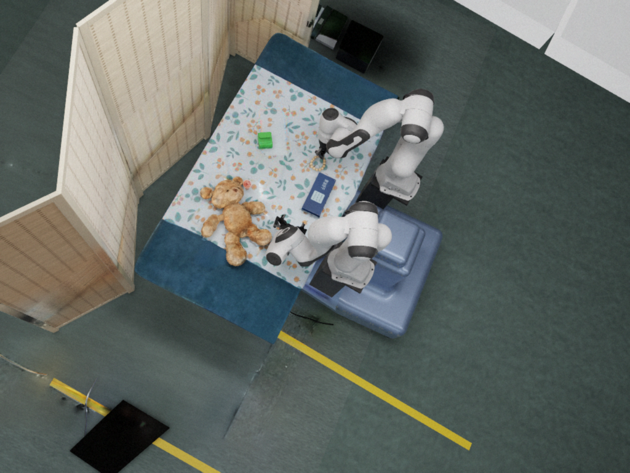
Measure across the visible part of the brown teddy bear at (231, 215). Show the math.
Real size: about 37.1 cm
Endpoints: (219, 182), (246, 258)
Size in the image = sqrt((246 - 219)^2 + (258 - 182)^2) = 81 px
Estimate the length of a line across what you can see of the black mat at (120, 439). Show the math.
Real size: about 26.3 cm
Endpoints: (101, 420), (136, 456)
Size in the image = sqrt((136 - 101)^2 + (456 - 420)^2) = 50 px
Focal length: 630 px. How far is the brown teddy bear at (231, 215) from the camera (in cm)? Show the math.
Depth = focal length * real size / size in the image = 630 * 37.1 / 81 = 288.6 cm
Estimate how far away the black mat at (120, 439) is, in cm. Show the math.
Depth = focal length * real size / size in the image = 630 * 26.3 / 50 = 331.4 cm
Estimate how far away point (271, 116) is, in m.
3.100
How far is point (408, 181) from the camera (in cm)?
301.1
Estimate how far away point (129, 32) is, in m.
2.267
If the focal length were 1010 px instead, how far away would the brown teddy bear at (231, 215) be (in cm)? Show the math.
Depth = focal length * real size / size in the image = 1010 * 37.1 / 81 = 462.6 cm
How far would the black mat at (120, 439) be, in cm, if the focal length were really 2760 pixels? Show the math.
Depth = focal length * real size / size in the image = 2760 * 26.3 / 50 = 1451.8 cm
